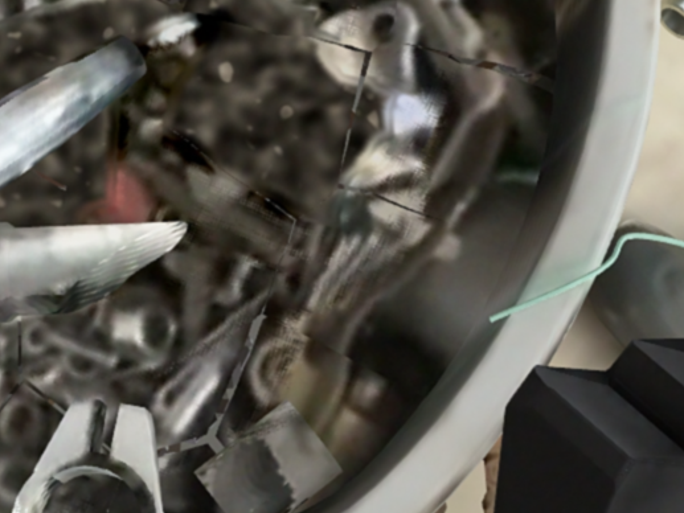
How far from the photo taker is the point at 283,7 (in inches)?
22.95

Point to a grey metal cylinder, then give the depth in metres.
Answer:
(42, 258), 0.548 metres

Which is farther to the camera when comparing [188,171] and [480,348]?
[188,171]

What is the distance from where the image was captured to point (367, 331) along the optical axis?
1.840 feet

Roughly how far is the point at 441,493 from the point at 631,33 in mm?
116

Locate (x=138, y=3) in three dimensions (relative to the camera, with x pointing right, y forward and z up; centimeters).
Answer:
(-5.2, 58.3, 6.5)

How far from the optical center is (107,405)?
55.7 cm

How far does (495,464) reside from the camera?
0.599 metres

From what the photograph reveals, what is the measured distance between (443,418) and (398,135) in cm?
8.8

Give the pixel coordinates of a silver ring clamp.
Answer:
[78, 438]

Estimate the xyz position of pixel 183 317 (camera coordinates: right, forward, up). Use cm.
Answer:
(-3.9, 56.5, -1.5)

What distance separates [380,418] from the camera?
1.836ft

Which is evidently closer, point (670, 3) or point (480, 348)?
point (480, 348)

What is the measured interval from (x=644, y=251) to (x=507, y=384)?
9.1cm

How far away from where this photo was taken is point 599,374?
0.302 m

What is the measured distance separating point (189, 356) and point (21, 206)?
0.058 m

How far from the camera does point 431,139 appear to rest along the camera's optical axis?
0.571 meters

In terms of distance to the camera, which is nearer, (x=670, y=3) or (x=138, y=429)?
(x=138, y=429)

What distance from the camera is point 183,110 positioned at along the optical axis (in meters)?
0.574

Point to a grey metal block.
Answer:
[283, 459]
